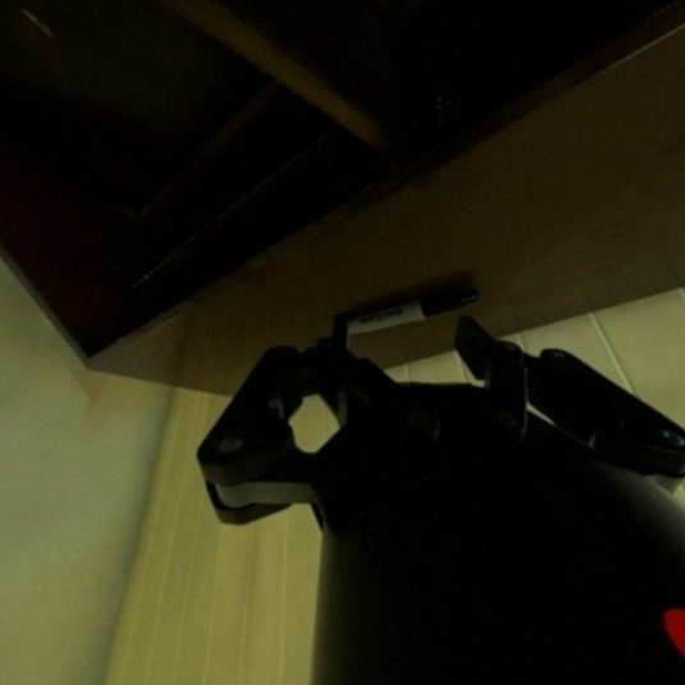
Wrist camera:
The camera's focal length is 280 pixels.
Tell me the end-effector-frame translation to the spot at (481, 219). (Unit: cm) 5.6 cm to the right, 6.0 cm up, 3.6 cm forward
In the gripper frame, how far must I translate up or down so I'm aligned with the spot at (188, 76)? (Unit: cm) 18.8 cm up
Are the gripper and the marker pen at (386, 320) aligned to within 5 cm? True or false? true
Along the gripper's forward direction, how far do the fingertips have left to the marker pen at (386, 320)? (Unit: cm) approximately 8.2 cm
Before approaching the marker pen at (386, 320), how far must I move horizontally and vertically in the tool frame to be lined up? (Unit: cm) 0.1 cm to the right, 3.3 cm down
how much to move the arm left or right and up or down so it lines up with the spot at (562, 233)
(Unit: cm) 12.3 cm to the right, 4.9 cm up
